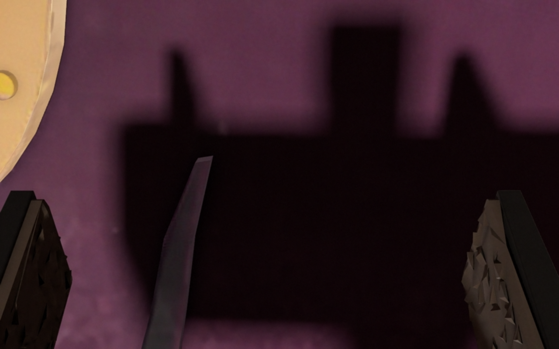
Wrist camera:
The distance from the fingertips to the spot at column 45, row 80 is 5 inches.
For the fingers to line up with the spot at column 21, row 63, the hand should shift 3 inches left.
Only counting the approach direction, the spot at column 21, row 63 is forward of the fingertip plane by 4 inches.
Aligning the TCP with the spot at column 148, row 323 requires a shift to the left.
